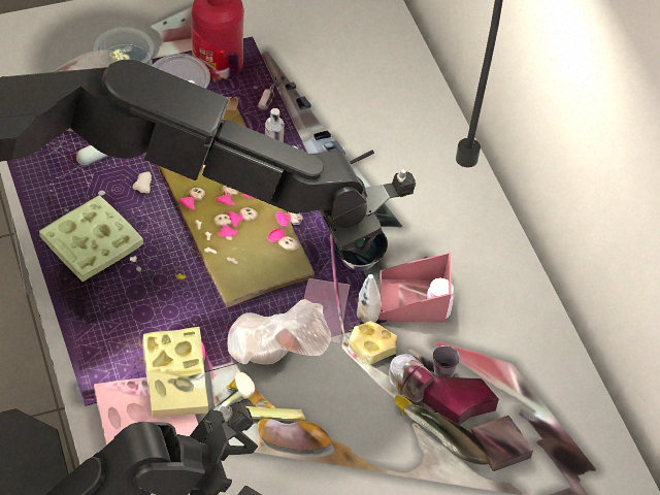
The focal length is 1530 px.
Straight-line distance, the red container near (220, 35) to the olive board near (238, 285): 0.4 m.
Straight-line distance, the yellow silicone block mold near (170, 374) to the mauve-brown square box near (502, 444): 0.5 m.
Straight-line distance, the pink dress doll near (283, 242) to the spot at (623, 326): 0.5 m.
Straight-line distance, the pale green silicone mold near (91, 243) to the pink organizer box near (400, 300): 0.5 m.
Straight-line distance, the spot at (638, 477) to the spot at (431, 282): 0.4 m.
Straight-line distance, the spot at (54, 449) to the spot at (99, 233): 0.5 m.
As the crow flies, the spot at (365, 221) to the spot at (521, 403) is 0.3 m.
